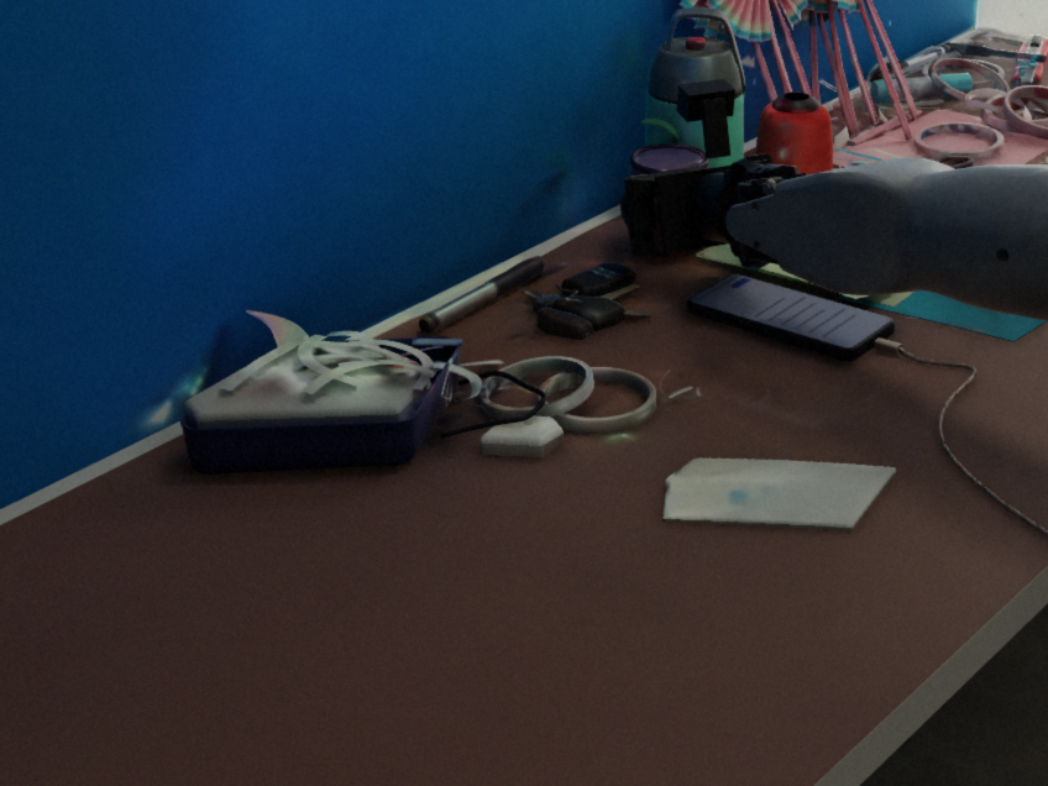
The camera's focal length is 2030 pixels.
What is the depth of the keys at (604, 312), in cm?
166.6
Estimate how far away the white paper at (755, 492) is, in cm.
140.2
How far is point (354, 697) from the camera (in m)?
1.19
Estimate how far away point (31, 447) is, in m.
1.40
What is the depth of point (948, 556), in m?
1.34
